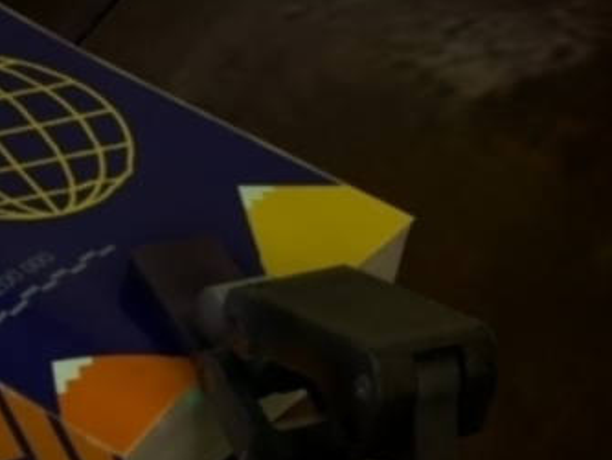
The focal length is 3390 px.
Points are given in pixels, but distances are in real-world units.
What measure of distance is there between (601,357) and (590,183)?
3.81 inches

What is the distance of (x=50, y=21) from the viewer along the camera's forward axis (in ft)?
3.839

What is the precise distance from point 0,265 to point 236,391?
66mm

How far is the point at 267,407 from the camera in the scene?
2.357ft

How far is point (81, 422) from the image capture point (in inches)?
26.50

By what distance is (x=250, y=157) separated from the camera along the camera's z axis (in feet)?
2.465

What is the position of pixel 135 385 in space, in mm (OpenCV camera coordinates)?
(-34, 31, 679)

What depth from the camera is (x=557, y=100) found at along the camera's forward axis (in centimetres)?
117.9

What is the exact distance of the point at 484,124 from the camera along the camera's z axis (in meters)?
1.159

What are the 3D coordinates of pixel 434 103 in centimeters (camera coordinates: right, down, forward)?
(4.4, -4.3, 116.5)

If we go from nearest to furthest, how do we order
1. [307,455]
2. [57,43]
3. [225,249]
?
1. [307,455]
2. [225,249]
3. [57,43]

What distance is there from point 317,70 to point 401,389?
56.0 cm

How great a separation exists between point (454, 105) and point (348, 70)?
3.9 cm

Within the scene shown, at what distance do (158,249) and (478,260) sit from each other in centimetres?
39.7

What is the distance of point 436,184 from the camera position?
112.5 centimetres

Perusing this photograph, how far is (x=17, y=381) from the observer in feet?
2.230

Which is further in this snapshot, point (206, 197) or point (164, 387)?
point (206, 197)

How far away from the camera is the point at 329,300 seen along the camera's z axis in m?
0.646

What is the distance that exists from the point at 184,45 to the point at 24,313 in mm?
486

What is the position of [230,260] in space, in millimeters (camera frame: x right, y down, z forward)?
(-16, 6, 707)

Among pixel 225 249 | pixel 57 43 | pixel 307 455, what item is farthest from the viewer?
pixel 57 43

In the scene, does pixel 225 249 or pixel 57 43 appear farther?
pixel 57 43
